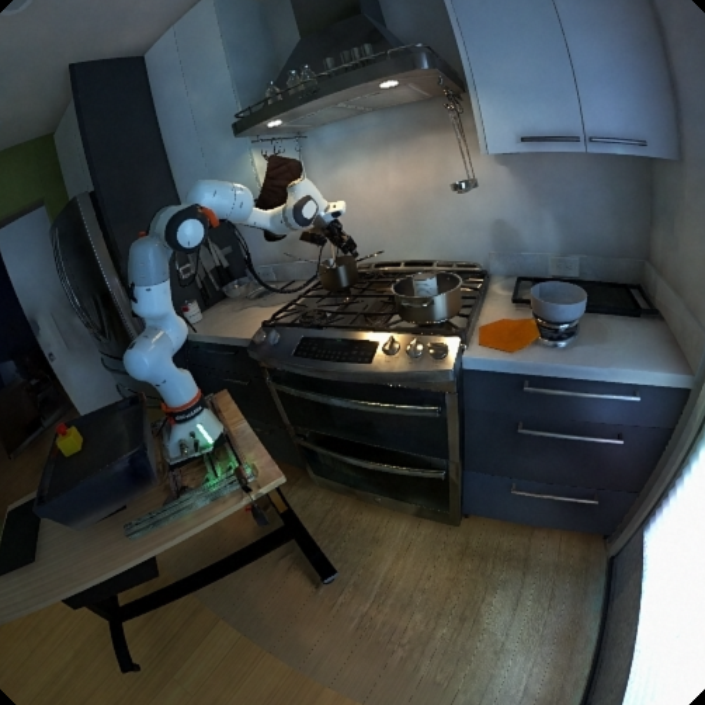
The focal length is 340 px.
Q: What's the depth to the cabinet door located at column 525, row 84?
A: The picture puts the cabinet door located at column 525, row 84 at a depth of 63.5 cm.
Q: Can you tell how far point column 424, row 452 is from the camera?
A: From where the picture was taken, point column 424, row 452 is about 109.2 cm away.
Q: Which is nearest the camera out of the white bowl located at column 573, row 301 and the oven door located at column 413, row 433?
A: Looking at the white bowl located at column 573, row 301 and the oven door located at column 413, row 433, what sits nearer the lens is the white bowl.
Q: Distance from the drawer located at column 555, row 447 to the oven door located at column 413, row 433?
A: The drawer located at column 555, row 447 lies at a distance from the oven door located at column 413, row 433 of about 46.8 cm.
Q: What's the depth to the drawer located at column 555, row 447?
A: In camera coordinates, the drawer located at column 555, row 447 has a depth of 88.8 cm.
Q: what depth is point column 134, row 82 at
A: Along the camera's viewing axis, point column 134, row 82 is 107.9 cm out.
